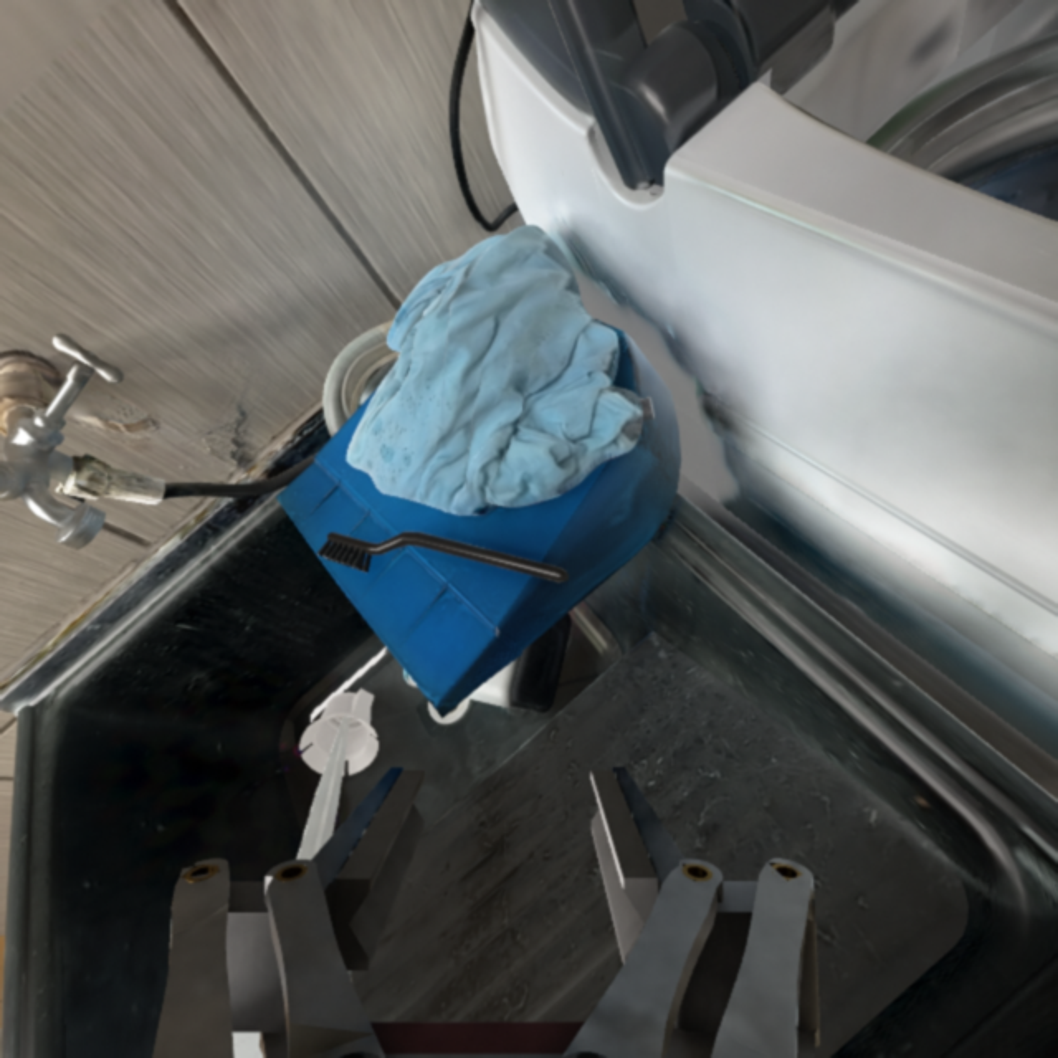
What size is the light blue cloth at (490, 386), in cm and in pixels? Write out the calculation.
Physical size ≈ 15.7 cm
Endpoints: (362, 471), (593, 319)
Size in the image = √((593 - 362)² + (471 - 319)²) = 277 px
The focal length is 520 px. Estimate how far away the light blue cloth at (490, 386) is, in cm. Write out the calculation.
Distance = focal length × physical size / size in the image = 520 × 15.7 / 277 = 29.5 cm
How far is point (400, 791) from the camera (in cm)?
15.9
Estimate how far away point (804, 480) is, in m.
0.345
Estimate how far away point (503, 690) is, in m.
0.473
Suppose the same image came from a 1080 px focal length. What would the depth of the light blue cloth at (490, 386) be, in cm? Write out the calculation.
Distance = focal length × physical size / size in the image = 1080 × 15.7 / 277 = 61.2 cm
